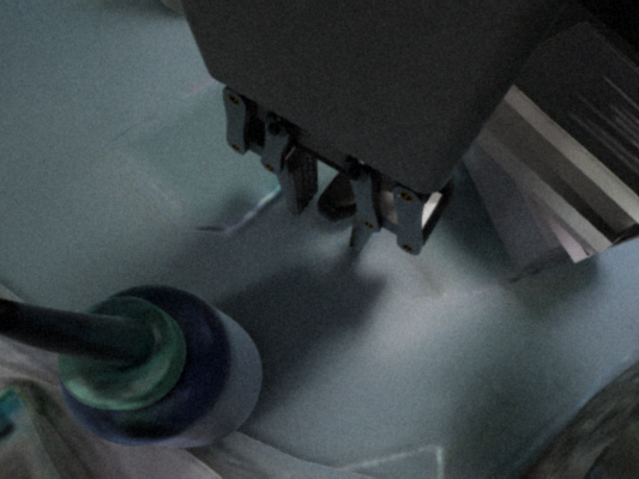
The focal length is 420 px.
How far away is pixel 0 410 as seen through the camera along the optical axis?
20.1 centimetres

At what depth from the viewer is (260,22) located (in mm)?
104

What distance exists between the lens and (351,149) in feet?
0.434

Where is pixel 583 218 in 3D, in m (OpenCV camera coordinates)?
(0.122, -0.010, 0.193)

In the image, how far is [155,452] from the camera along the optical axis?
19.8 centimetres

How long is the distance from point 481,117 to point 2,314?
0.096 meters

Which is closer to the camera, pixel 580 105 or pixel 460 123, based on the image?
pixel 460 123

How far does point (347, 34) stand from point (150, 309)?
0.085 meters

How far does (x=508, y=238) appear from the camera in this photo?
25.2cm

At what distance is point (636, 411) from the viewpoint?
0.180 meters

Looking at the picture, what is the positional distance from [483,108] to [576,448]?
0.587 ft

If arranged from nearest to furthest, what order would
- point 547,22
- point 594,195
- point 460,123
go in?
1. point 547,22
2. point 460,123
3. point 594,195

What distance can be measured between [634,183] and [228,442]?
0.217m

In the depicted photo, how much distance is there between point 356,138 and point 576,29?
0.495ft

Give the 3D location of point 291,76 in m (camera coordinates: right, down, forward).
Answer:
(-0.008, -0.046, 0.117)

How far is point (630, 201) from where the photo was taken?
0.171 m

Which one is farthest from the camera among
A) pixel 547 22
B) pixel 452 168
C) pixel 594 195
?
pixel 594 195

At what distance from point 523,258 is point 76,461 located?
0.255 metres

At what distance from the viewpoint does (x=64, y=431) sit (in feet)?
0.667

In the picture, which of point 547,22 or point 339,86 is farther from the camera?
point 339,86

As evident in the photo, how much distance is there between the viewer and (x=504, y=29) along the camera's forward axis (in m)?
0.069

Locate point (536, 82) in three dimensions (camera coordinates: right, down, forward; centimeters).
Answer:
(9.8, -7.1, 18.9)

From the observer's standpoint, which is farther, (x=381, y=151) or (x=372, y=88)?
(x=381, y=151)
